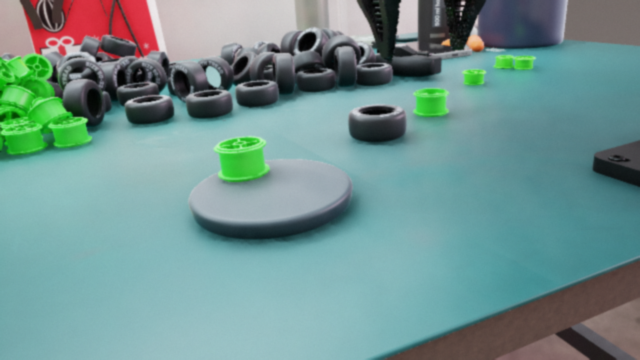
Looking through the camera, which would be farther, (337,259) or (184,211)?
(184,211)

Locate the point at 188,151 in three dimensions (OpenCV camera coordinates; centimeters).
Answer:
(-11.5, -2.5, 43.1)

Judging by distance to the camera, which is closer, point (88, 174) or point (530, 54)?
point (88, 174)

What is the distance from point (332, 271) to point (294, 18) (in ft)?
3.032

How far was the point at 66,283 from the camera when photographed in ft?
0.800

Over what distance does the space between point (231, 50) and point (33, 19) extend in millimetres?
297

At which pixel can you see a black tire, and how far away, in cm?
(159, 113), 52.5 cm

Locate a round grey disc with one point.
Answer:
(293,204)

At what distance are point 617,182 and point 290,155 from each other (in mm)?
232

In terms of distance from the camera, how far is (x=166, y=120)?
0.541m

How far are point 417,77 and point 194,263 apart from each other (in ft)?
1.634

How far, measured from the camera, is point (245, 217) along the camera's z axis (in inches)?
10.64

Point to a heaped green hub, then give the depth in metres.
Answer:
[67,128], 0.461 metres

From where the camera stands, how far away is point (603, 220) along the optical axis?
266mm

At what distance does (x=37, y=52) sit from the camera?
2.485 feet

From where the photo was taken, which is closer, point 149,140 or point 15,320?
point 15,320

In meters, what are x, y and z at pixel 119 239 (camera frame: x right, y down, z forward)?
(-0.116, 0.034, 0.284)

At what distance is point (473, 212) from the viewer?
11.24 inches

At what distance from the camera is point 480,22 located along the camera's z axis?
0.884m

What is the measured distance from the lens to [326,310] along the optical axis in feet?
0.688
